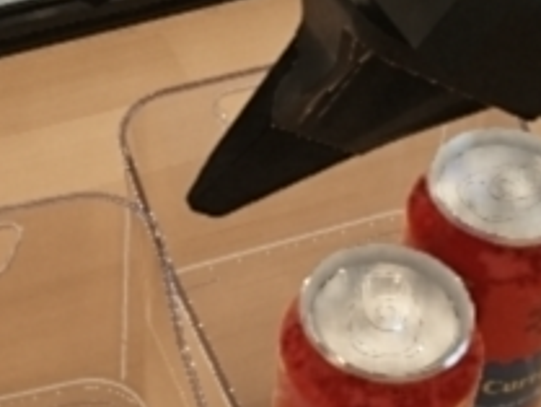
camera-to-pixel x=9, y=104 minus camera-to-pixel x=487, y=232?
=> ~212 mm
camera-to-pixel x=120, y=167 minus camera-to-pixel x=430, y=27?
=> ~420 mm
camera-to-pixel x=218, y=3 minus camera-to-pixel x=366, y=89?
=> ~449 mm
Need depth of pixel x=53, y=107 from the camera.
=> ~686 mm
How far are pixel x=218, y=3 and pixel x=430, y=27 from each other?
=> ~513 mm
